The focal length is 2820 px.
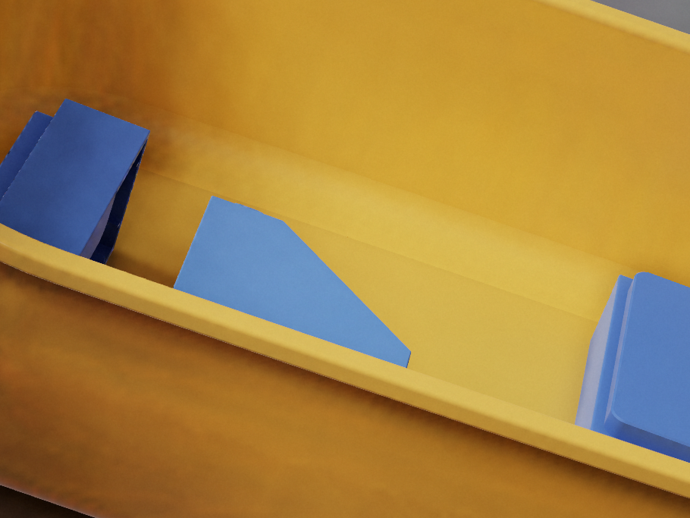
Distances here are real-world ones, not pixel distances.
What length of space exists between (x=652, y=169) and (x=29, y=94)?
0.141 metres

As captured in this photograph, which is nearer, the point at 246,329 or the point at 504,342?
the point at 246,329

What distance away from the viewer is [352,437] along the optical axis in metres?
0.499

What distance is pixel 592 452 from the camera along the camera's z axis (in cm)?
48.8

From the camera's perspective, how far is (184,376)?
1.632 feet

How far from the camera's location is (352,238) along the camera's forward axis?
0.639 metres

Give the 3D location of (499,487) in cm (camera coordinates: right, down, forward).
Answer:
(2.7, 4.1, 50.0)

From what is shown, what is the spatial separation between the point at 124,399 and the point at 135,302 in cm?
2.5

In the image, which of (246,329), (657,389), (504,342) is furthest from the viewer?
(504,342)

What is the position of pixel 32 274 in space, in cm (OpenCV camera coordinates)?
(-5.4, 0.3, 48.5)

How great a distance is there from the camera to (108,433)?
0.509m

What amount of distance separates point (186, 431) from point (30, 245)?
0.152 ft

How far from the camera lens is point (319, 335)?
545 millimetres

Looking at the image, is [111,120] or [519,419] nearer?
[519,419]

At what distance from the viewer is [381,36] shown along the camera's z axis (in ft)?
2.068

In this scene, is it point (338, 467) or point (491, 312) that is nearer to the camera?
point (338, 467)

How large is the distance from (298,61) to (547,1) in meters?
0.058

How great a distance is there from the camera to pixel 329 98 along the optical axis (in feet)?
2.093

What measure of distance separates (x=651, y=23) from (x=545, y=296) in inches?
2.64

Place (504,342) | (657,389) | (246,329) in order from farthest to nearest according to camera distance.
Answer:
(504,342) → (657,389) → (246,329)

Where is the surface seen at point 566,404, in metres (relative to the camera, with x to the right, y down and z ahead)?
(0.048, 0.032, 0.610)

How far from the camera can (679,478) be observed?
489 mm

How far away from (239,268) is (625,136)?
0.119 m
